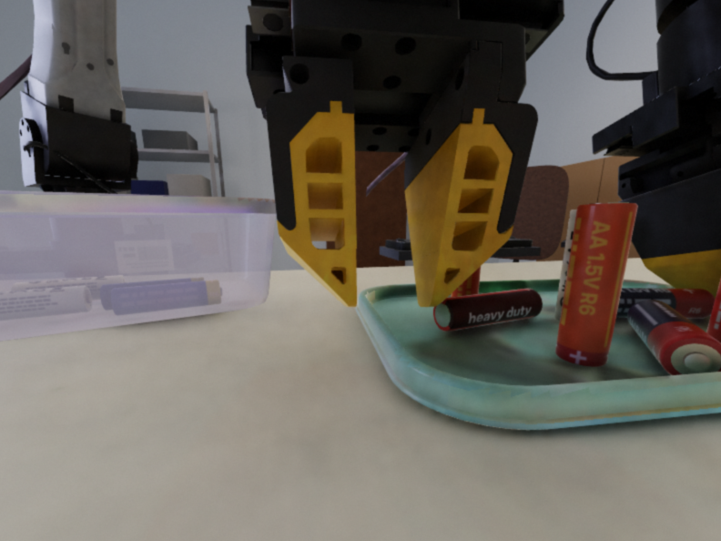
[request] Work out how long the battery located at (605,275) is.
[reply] 4.8 cm
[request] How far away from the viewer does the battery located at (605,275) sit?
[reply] 8.7 cm
